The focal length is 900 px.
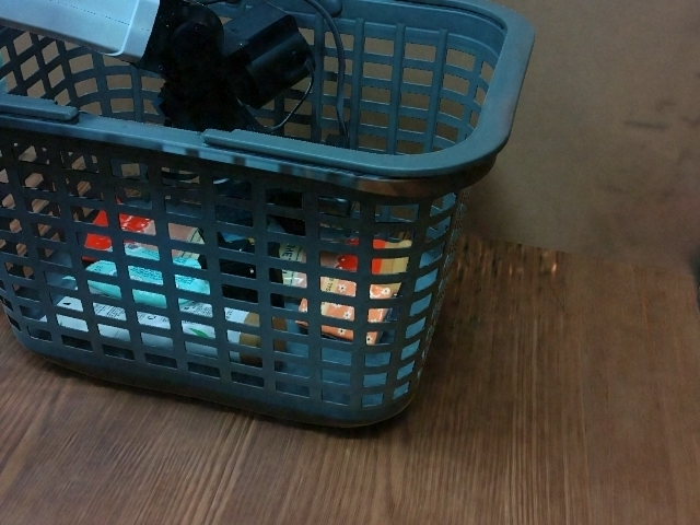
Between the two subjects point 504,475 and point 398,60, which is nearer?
point 504,475

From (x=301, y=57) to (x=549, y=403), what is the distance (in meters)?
0.357

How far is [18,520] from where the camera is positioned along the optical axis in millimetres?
647

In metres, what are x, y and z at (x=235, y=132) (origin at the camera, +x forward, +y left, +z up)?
(0.543, 0.069, 0.078)

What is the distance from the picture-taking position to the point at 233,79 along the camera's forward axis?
750 mm

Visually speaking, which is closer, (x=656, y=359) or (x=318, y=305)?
(x=318, y=305)

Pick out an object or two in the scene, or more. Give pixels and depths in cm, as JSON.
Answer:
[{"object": "grey plastic basket", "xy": [501, 37], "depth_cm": 71.5}]

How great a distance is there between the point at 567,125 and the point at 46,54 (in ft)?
1.838

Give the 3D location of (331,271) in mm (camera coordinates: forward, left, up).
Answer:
(601, 12, -6)

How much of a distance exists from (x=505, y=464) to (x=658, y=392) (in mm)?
168

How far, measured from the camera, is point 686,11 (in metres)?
0.775

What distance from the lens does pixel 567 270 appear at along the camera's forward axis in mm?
918

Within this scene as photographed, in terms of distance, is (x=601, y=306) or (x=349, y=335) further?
(x=601, y=306)

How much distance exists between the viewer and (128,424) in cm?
72.5

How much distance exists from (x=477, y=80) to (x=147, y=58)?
0.894 feet

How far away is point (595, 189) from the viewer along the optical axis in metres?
0.894

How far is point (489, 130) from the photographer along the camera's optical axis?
557mm

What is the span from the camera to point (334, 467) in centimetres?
69.7
